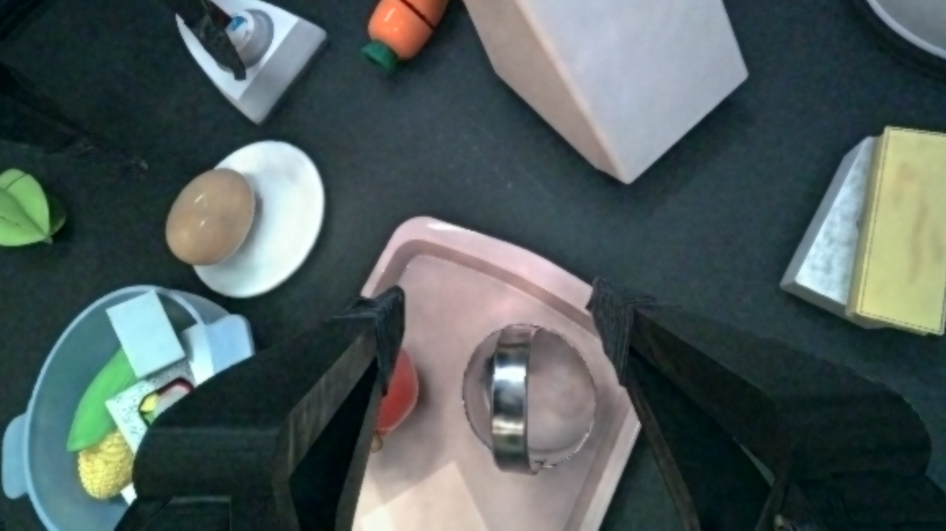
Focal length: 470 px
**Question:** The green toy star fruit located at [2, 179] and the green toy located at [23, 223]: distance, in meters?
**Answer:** Straight line: 0.049 meters.

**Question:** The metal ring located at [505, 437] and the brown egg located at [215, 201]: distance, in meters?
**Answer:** Straight line: 0.208 meters.

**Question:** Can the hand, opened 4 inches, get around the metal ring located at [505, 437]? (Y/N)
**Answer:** Y.

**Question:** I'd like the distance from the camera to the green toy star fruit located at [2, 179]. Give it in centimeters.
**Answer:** Close to 34.0 centimeters.

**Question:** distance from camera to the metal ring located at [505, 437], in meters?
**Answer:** It's 0.155 meters away.

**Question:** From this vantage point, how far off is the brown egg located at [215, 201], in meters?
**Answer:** Close to 0.267 meters.

